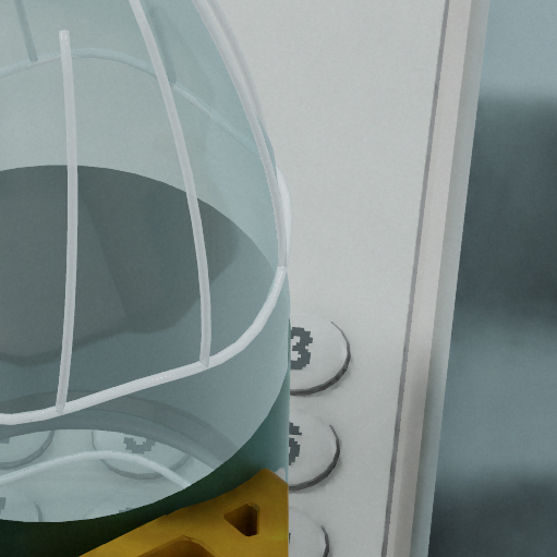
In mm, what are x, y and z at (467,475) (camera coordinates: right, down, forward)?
(39, 40, 660)

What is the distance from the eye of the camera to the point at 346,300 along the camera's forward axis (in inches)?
24.42

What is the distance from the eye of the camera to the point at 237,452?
403 millimetres

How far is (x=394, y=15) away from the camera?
2.095ft

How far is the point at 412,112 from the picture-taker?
0.630m

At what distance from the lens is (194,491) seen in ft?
1.315

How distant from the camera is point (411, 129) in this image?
629 millimetres

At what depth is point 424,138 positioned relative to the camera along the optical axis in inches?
24.73

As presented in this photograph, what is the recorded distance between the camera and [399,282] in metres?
0.620

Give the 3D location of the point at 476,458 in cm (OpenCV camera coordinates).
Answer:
(4.1, 3.7, 66.2)

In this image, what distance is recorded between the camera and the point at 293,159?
2.071 feet

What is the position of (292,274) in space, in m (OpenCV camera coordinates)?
(0.003, -0.001, 0.624)
